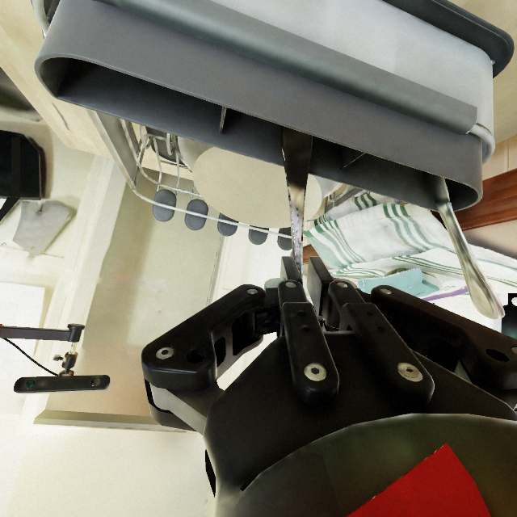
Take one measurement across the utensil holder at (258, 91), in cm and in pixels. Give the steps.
True span ≈ 25.9 cm
Edges: (50, 25), (482, 154)
Span in the image = √((482 - 50)² + (154 - 25)²) = 451 px
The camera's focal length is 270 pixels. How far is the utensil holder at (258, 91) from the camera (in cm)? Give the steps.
Depth = focal length × true span / span in the image = 270 × 25.9 / 451 = 15.5 cm
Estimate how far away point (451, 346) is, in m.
0.110
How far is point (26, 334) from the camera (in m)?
0.539
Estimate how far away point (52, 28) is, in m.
0.135
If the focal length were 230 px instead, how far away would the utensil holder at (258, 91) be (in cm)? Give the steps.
Depth = focal length × true span / span in the image = 230 × 25.9 / 451 = 13.2 cm
